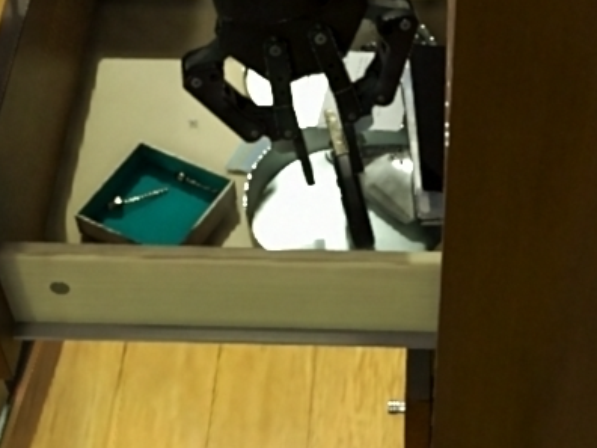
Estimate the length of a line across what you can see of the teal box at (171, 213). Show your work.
True span ≈ 7.5 cm
Edge pixels: (101, 184), (212, 230)
Apparent span = √((212 - 101)² + (230 - 184)²) = 120 px
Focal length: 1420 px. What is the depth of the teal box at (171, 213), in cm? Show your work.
Distance = focal length × true span / apparent span = 1420 × 7.5 / 120 = 88.8 cm
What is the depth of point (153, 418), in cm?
195.4
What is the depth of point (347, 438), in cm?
192.6
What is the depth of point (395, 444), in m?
1.918
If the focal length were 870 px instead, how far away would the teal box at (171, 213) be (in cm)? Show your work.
Distance = focal length × true span / apparent span = 870 × 7.5 / 120 = 54.4 cm
